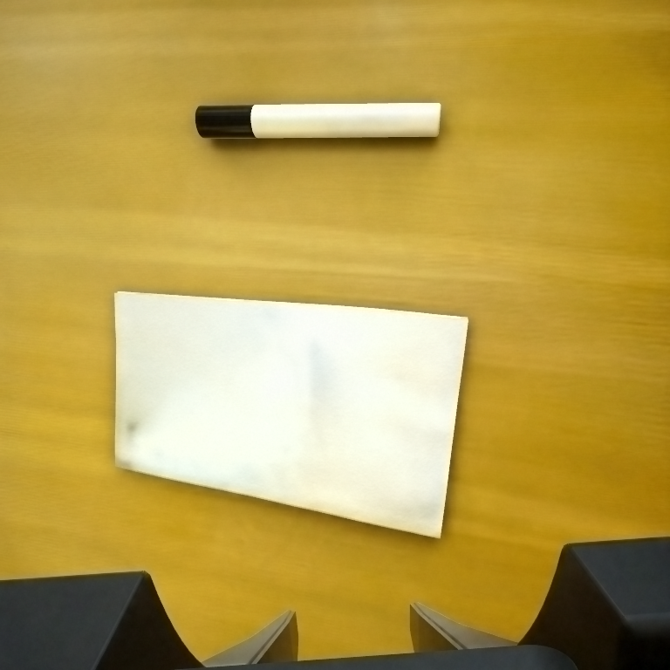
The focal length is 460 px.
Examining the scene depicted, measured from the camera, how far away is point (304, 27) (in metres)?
0.283

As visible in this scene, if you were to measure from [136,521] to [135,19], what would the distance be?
12.78 inches

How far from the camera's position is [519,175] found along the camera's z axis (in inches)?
9.88

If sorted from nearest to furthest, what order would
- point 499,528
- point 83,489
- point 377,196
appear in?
1. point 499,528
2. point 377,196
3. point 83,489

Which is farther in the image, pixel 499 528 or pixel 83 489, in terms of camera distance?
pixel 83 489

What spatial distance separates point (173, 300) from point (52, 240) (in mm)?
103

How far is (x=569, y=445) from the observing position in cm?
23.6

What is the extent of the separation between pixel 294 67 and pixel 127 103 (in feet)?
0.374

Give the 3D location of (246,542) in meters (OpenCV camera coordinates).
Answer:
(-0.051, 0.119, 0.264)

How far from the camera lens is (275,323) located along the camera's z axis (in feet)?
0.864

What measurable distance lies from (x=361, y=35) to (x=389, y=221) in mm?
116

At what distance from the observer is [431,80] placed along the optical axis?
265 mm

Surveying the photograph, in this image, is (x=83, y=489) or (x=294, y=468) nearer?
(x=294, y=468)

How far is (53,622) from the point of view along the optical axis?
43 mm

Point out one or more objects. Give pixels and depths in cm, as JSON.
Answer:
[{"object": "white folded paper", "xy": [343, 434], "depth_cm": 25.0}, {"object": "marker", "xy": [383, 122], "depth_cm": 25.1}]

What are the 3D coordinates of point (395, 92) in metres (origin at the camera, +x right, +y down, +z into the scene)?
(0.035, -0.142, 0.268)

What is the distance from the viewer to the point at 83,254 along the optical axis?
300mm

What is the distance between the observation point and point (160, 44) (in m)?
0.301
